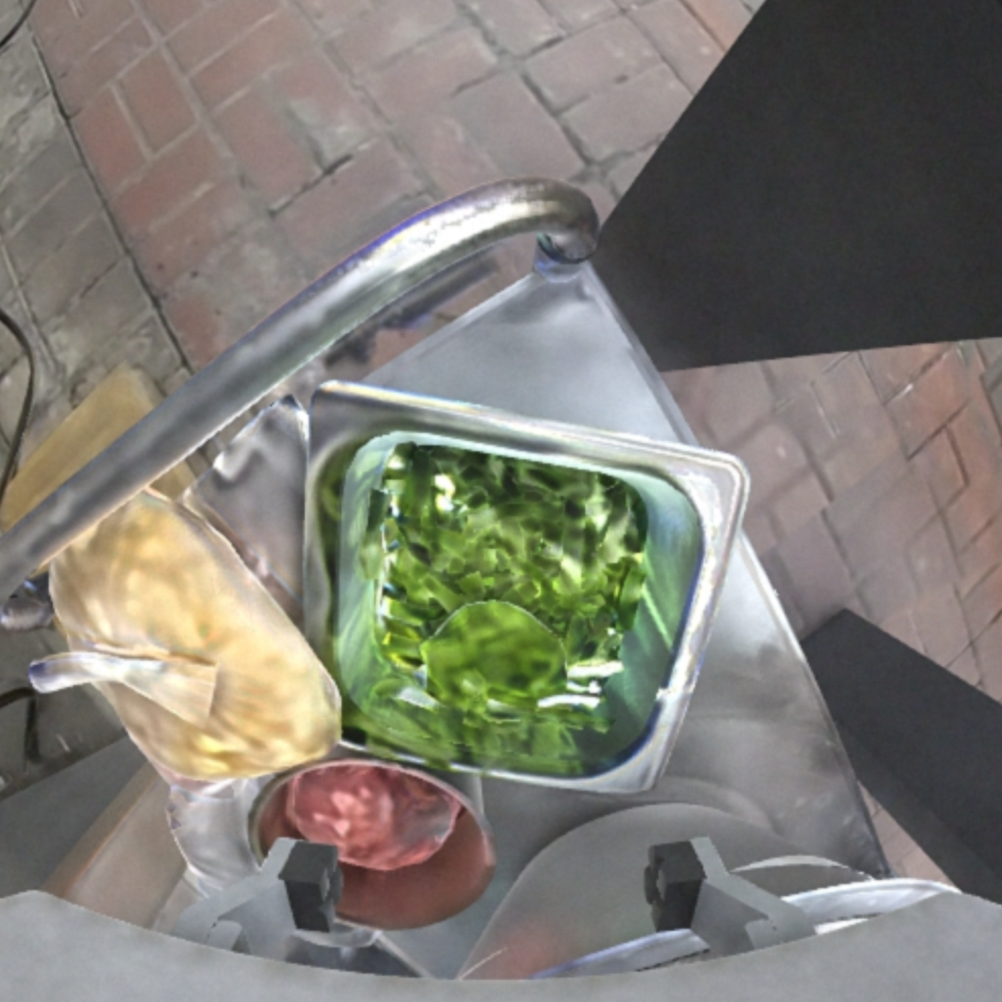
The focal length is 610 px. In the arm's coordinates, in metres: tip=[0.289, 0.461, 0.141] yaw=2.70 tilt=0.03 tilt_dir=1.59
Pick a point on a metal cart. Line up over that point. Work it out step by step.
Metal cart: at (238, 372)
Where the gripper would land: (488, 669)
Error right in the picture ≈ -0.074 m
Error up in the picture ≈ 0.120 m
Picture right, in the arm's axes = (cos(yaw), sin(yaw)) = (cos(2.70), sin(2.70)) = (-0.904, 0.427)
Picture up, in the arm's axes = (-sin(yaw), cos(yaw)) = (-0.427, -0.904)
Move = error right * picture right + error up * picture up = -0.074 * (-0.904, 0.427) + 0.120 * (-0.427, -0.904) = (0.016, -0.140) m
Goal = tip + move = (0.289, 0.461) + (0.016, -0.140) = (0.305, 0.321) m
Length of the move = sqrt(0.016^2 + (-0.140)^2) = 0.141 m
Already lined up (within 0.02 m)? 0.141 >= 0.02, so no
